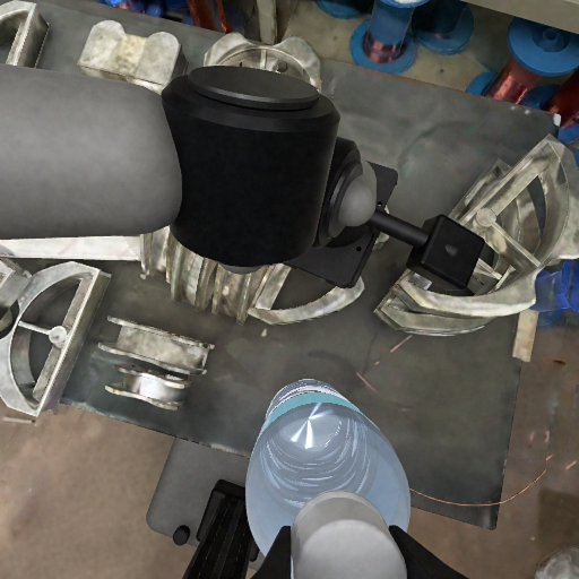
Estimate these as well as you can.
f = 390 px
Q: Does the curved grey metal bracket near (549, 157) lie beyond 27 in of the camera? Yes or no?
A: no
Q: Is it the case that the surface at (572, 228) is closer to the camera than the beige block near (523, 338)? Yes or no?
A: yes
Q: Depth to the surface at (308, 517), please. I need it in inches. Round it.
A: About 5 in from the camera.
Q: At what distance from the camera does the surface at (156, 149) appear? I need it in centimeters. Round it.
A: Around 13 cm.
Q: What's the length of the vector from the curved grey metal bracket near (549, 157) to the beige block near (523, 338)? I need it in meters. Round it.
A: Approximately 0.17 m.
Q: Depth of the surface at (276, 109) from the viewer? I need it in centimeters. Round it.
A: Somewhere near 12 cm.
